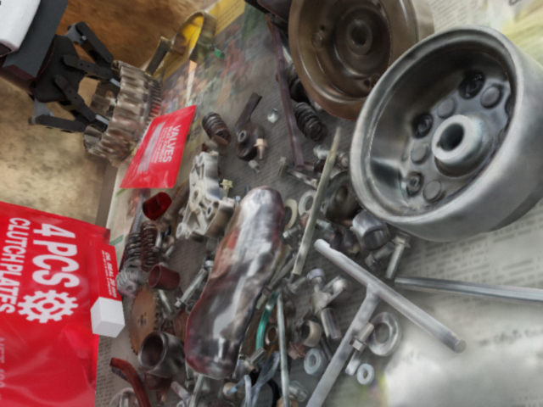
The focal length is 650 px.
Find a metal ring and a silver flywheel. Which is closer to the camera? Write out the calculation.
Metal ring: at (373, 335), depth ≈ 39.8 cm
Silver flywheel: at (461, 156), depth ≈ 34.9 cm
Depths: 34.9 < 39.8
Closer to the camera: silver flywheel
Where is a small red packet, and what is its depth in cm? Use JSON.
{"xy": [154, 152], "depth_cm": 73.0}
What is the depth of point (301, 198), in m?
0.506
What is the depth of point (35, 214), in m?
0.768
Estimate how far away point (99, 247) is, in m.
0.732
